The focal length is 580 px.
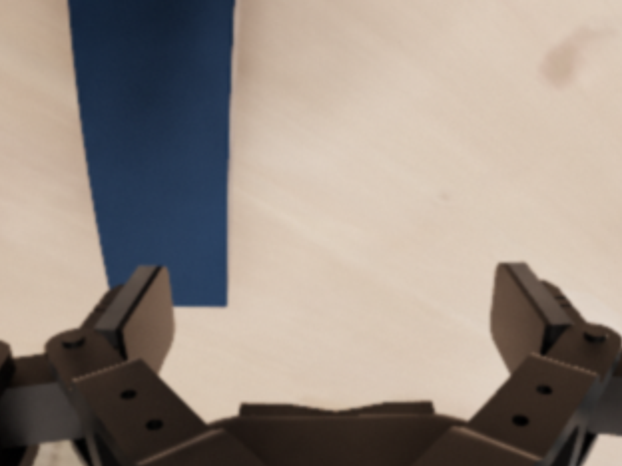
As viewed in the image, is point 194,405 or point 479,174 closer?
point 479,174

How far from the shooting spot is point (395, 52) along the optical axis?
0.690ft

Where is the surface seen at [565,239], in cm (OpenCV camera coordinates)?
(13.4, 0.4, 28.8)

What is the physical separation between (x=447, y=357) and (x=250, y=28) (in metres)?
0.24

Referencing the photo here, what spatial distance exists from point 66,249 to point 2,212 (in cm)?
3.7

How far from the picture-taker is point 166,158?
0.639 ft

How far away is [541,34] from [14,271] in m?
0.27

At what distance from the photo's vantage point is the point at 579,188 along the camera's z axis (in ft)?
0.87

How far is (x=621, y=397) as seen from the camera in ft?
0.32

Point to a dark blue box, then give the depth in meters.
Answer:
[174, 34], 0.164 meters

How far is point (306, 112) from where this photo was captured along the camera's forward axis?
0.23 m

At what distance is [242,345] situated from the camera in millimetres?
325

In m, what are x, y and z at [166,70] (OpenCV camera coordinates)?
(-0.045, -0.050, 0.172)

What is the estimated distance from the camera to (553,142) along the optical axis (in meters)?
0.24

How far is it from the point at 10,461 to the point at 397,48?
0.18 meters

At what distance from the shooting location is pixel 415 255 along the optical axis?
0.29 m
